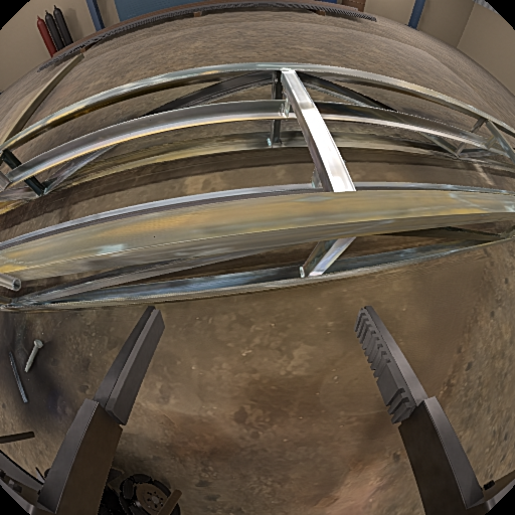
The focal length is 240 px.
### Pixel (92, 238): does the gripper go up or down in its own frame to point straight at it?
In the gripper's frame, pointing straight at pixel (92, 238) requires the gripper to move down.

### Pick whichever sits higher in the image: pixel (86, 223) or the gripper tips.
Pixel (86, 223) is higher in the image.

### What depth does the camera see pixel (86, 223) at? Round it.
Pixel (86, 223) appears at a camera distance of 0.38 meters.

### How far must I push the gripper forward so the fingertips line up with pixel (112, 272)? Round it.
The approach depth from the fingertips to pixel (112, 272) is about 0.29 meters.

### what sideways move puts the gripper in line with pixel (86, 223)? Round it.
Lining my fingers up with pixel (86, 223) takes a sideways move of 0.34 meters left.

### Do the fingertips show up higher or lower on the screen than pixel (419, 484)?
In the photo, the fingertips appear higher than pixel (419, 484).

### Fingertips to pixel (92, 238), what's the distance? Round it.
From the fingertips, the distance to pixel (92, 238) comes to 0.30 meters.

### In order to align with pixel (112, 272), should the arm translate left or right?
To grasp pixel (112, 272), the jaws have to slide left.

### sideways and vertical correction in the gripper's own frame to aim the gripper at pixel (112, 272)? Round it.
The in-plane displacement from the gripper axis to pixel (112, 272) amounts to 0.30 meters left and 0.14 meters down.

